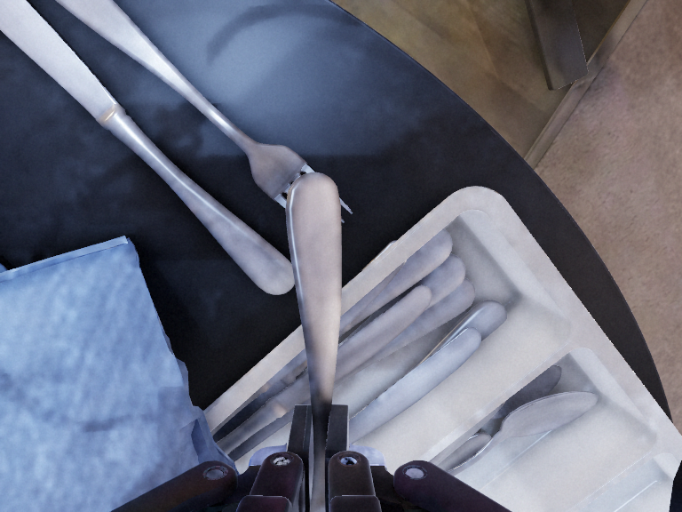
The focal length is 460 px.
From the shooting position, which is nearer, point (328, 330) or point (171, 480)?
point (171, 480)

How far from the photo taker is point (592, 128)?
100.2 centimetres

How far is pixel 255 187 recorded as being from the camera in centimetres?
22.9

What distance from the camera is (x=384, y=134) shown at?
23.0cm

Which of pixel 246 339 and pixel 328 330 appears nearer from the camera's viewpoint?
pixel 328 330

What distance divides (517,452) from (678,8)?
107.8 cm

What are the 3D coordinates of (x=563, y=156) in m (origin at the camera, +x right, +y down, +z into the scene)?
(0.485, -0.216, 1.013)

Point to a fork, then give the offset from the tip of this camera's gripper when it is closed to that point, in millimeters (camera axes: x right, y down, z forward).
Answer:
[109,20], offset (-90, -165, 15)

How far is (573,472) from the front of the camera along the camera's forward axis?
0.27 meters

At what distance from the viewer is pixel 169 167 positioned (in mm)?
214

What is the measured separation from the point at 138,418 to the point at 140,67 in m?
0.15

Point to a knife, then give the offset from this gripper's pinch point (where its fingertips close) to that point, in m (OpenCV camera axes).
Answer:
(376, 409), offset (0.028, 0.020, 0.084)

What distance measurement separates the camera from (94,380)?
0.655 feet

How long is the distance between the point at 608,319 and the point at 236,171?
0.767ft

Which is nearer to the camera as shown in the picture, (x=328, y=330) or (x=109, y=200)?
(x=328, y=330)

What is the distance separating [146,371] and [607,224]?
1.13 m

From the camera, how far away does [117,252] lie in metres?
0.21

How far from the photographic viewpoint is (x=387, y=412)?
0.26 metres

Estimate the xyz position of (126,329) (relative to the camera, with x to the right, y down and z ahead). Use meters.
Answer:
(-0.095, 0.033, 0.206)

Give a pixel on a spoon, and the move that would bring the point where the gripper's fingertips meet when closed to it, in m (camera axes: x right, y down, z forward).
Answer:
[529, 418], offset (0.125, 0.034, 0.109)
